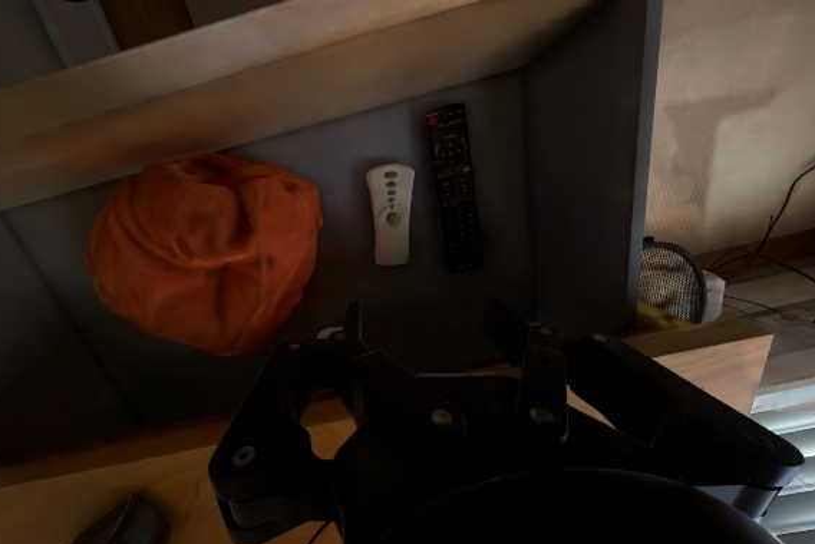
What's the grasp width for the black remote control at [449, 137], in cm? 5.1 centimeters wide.
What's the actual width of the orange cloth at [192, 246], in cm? Probably around 24.4 centimeters.
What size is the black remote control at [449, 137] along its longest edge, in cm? About 20.7 centimeters.
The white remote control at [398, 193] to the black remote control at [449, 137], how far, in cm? About 8.9 centimeters.
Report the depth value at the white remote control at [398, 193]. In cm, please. Roughly 35.0 centimeters.
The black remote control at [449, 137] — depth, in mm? It's 336 millimeters away.
